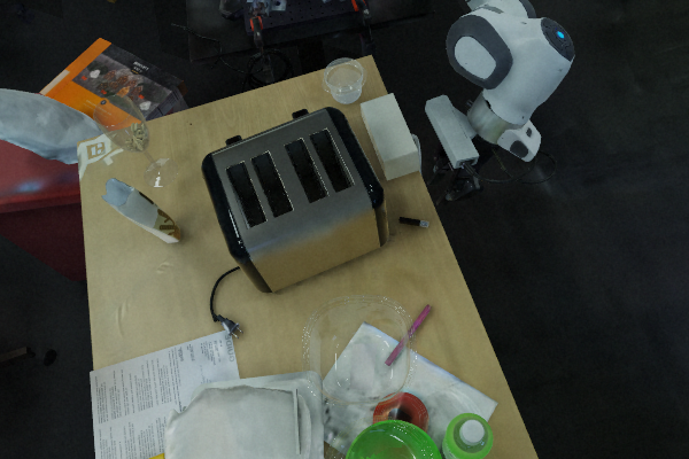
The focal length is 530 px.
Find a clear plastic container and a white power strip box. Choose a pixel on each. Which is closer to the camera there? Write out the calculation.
Clear plastic container: pixel (351, 335), depth: about 98.1 cm
White power strip box: pixel (391, 135), depth: about 109.8 cm
Compare the depths: 98.1 < 109.8
Closer to the camera: clear plastic container
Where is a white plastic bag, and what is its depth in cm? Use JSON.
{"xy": [52, 118], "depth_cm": 131.7}
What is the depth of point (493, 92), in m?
0.807
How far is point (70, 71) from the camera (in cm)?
155.3
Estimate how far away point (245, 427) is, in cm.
82.5
